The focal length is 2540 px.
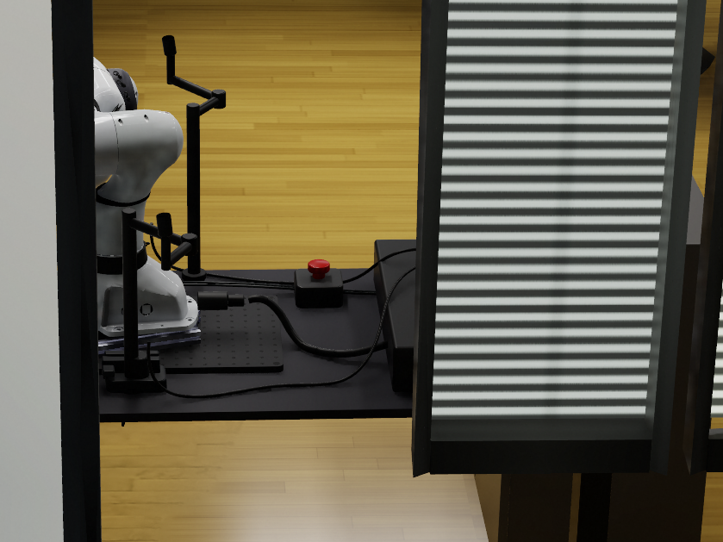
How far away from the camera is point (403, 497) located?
600.8 cm

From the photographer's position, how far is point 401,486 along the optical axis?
6.058 meters

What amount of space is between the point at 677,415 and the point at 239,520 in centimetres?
108.6

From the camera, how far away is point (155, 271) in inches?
179.69

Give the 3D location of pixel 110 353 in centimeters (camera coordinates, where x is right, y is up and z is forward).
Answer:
(-44.1, -14.6, 446.9)

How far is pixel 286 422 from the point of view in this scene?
6.348 m

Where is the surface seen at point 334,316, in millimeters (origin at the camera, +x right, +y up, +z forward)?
(-50, -85, 4752)

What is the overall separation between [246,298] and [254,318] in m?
0.089

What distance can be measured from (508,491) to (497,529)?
4.04 inches

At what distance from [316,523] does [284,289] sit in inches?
45.83

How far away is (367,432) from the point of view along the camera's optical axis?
20.710ft

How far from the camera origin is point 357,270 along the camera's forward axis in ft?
16.233

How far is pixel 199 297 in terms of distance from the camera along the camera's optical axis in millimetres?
4602

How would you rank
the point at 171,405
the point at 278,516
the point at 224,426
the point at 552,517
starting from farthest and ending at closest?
the point at 224,426, the point at 278,516, the point at 552,517, the point at 171,405

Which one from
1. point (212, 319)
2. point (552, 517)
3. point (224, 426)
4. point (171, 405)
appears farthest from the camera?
point (224, 426)

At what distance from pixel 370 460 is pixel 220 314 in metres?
1.530

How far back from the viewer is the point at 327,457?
20.280 feet

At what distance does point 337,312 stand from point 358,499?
130.9cm

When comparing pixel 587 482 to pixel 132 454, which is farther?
pixel 132 454

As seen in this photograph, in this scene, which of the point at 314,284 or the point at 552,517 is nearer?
the point at 314,284

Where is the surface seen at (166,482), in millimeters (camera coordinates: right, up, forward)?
(-464, -503, 6048)

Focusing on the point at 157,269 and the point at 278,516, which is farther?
the point at 278,516

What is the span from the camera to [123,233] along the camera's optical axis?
4336 mm
